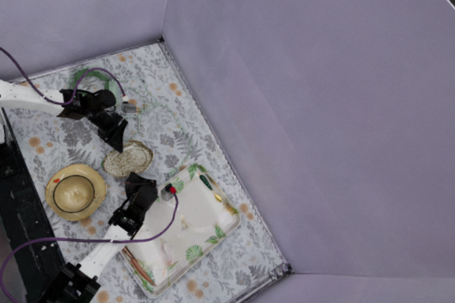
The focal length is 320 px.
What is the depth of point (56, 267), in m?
1.05
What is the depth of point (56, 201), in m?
1.06
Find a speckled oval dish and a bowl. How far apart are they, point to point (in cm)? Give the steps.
Speckled oval dish: at (140, 158), depth ≈ 114.4 cm
Bowl: at (74, 192), depth ≈ 112.9 cm
Offset in the image plane ≈ 26.2 cm
Depth offset = 114.4 − 112.9 = 1.5 cm
Total distance = √(offset in the image plane² + depth offset²) = √(26.2² + 1.5²) = 26.2 cm
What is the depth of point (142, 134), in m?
1.30
